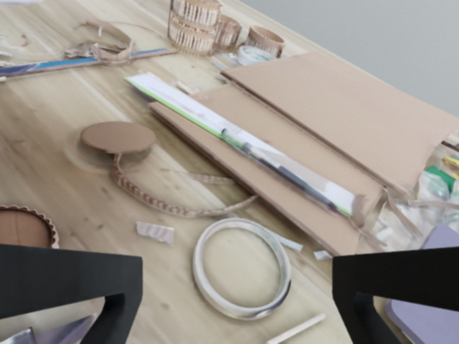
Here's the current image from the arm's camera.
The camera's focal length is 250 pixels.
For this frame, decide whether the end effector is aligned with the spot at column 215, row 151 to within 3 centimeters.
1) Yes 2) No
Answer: 2) No
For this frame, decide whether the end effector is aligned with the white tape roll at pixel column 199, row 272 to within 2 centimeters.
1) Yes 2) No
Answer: 2) No
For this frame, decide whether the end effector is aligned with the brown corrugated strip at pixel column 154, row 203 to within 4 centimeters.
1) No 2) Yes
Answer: 1) No
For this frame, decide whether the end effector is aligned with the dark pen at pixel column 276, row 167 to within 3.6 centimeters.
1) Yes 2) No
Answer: 2) No
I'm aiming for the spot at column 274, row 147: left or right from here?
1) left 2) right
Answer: 2) right
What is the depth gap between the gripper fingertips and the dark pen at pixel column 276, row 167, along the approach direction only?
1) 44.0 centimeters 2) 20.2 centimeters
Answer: 2) 20.2 centimeters
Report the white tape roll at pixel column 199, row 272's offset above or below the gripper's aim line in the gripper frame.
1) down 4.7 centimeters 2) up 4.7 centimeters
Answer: 1) down 4.7 centimeters
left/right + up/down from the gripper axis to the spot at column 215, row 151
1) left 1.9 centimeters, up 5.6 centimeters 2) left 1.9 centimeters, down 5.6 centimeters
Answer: 1) left 1.9 centimeters, up 5.6 centimeters
